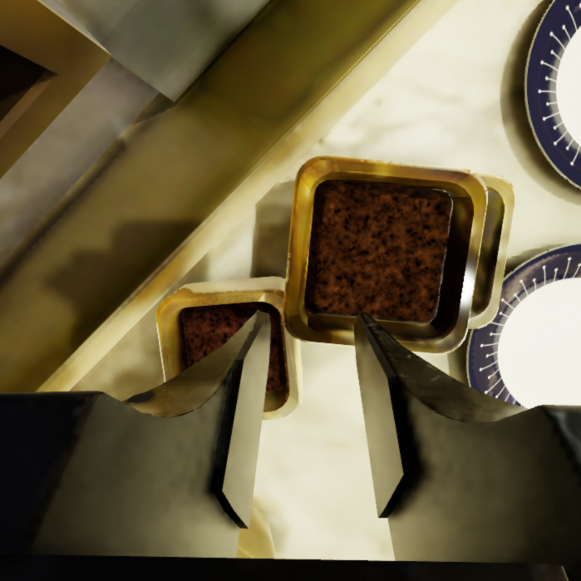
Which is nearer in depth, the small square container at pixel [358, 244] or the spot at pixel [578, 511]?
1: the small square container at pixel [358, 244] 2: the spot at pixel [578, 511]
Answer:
2
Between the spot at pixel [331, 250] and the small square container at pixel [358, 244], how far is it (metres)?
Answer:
0.014 m.
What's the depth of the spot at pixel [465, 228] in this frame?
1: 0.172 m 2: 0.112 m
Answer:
1
